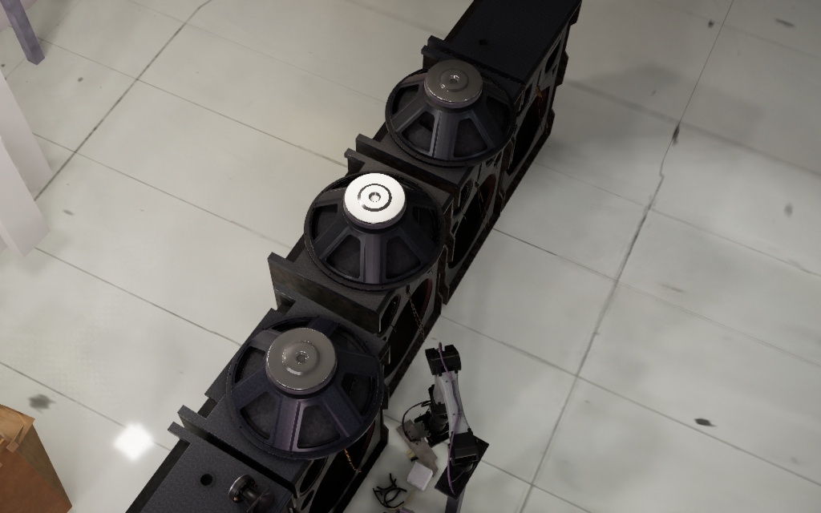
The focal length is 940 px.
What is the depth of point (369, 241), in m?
2.88
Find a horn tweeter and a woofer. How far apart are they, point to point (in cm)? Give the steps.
Horn tweeter: pixel (252, 495), depth ≈ 251.1 cm
Woofer: pixel (396, 233), depth ≈ 289.0 cm
Offset in the image plane ≈ 80.6 cm
Depth offset = 289.0 − 251.1 = 37.9 cm
Straight-line distance = √(offset in the image plane² + depth offset²) = √(80.6² + 37.9²) = 89.1 cm
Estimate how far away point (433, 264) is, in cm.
296.3
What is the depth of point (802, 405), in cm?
368.1
